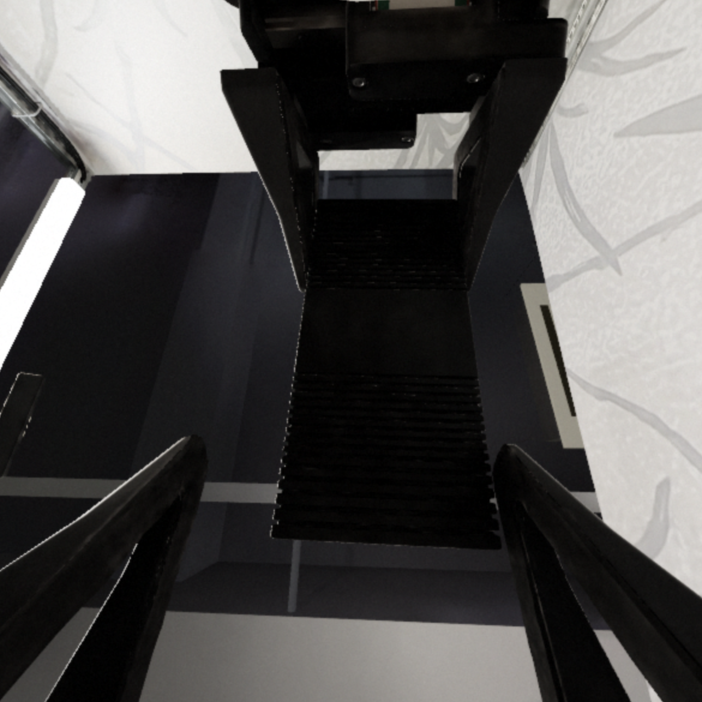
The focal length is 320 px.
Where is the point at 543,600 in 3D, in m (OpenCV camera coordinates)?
(0.047, 0.061, 0.077)

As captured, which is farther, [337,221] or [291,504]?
[337,221]

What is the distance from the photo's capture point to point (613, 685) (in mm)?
69

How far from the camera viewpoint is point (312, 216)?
0.153m

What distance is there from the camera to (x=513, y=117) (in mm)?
102

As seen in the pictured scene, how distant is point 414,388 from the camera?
11.0 cm

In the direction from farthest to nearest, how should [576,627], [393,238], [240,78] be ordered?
[393,238] → [240,78] → [576,627]

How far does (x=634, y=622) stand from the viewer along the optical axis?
0.162 ft

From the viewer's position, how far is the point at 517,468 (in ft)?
0.272

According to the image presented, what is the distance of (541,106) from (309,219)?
0.099 metres

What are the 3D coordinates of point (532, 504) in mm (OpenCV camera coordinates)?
(44, 37, 76)

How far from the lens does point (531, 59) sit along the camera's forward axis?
9.5 cm

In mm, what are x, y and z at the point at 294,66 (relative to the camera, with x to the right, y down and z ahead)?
(-24, -122, 133)

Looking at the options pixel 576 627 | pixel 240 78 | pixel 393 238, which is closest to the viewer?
pixel 576 627

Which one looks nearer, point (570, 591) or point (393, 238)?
point (570, 591)

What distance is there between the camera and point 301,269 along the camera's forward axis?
0.451 ft

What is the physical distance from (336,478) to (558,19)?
0.514 feet

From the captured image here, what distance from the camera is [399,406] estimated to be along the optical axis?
107 millimetres

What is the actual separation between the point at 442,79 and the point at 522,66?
0.025 m

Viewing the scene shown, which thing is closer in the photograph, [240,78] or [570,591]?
[570,591]

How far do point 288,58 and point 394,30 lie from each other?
0.178 feet

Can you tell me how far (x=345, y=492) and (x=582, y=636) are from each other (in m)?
0.065

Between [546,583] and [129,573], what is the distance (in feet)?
0.341
